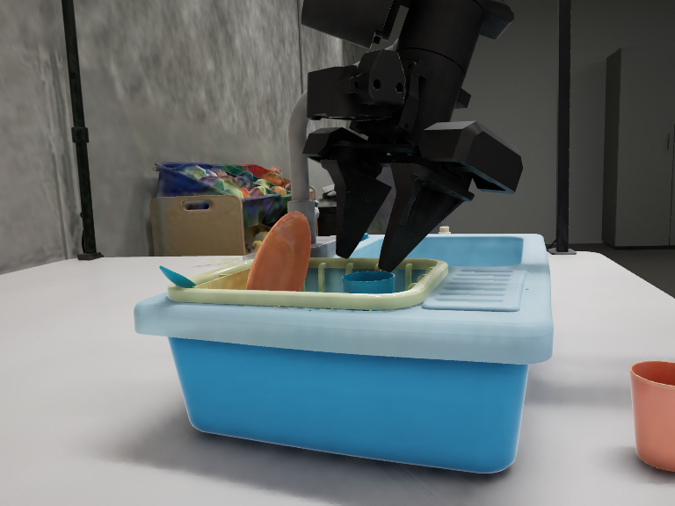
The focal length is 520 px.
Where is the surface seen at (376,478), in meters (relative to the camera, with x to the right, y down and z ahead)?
(0.023, 0.132, 0.308)

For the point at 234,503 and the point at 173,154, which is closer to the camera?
the point at 234,503

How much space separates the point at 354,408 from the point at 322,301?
0.067m

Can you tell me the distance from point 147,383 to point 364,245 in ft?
0.860

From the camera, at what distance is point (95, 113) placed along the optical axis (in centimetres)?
143.7

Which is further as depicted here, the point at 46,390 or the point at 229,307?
the point at 46,390

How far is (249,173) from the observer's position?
203.1 cm

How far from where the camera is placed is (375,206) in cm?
42.8

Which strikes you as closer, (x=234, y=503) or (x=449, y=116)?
(x=234, y=503)

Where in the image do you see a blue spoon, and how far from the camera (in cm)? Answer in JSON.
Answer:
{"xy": [183, 280], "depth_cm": 34.4}

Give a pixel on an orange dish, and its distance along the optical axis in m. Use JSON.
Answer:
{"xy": [286, 267], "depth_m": 0.414}

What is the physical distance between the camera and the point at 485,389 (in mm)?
285

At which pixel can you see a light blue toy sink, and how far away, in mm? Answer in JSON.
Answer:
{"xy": [510, 323], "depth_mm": 265}

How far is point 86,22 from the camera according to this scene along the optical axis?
1408 mm

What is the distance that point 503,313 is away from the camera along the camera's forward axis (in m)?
0.283

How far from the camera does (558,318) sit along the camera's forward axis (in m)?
0.606

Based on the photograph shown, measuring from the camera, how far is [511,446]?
0.981 ft

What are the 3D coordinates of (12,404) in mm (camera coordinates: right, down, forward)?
(-272, 127, 438)

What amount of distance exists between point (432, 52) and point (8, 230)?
3.588ft

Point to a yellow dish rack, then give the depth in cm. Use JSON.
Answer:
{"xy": [235, 279], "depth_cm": 39.9}

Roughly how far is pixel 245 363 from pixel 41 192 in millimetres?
1111
